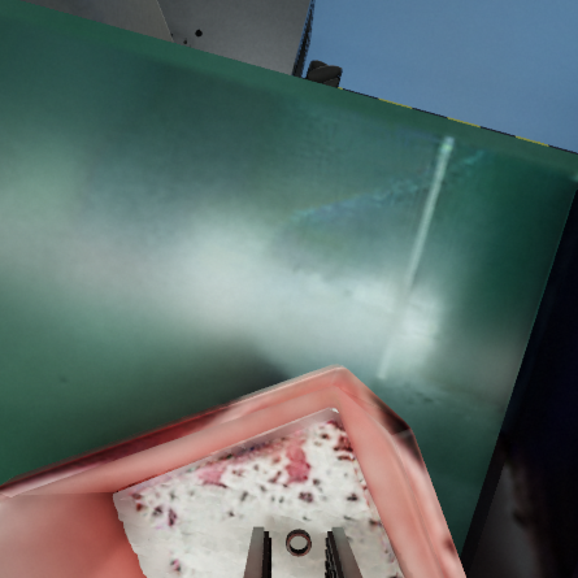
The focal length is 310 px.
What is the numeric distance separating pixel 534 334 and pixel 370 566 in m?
0.12

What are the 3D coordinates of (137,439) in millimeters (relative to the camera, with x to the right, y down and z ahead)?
(-47, 48, 89)

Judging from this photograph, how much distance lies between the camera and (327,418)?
127 millimetres

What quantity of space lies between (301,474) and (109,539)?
0.08m

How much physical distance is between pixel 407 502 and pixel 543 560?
7.6 cm

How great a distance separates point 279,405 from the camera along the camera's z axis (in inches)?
3.77

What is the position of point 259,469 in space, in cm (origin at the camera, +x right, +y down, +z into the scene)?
(-1.4, 8.0, 12.4)

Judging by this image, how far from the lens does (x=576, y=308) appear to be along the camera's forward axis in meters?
0.12

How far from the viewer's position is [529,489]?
0.11m

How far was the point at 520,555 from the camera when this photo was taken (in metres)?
0.11

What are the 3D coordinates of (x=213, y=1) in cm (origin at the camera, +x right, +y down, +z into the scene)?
(-14.3, -50.2, 64.9)

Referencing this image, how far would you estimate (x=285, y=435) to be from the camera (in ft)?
0.41

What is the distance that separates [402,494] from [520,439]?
85mm

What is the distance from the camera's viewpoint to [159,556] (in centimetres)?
11.9

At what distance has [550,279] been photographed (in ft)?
0.47

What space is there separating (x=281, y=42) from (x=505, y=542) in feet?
2.50

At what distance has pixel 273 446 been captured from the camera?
0.13m
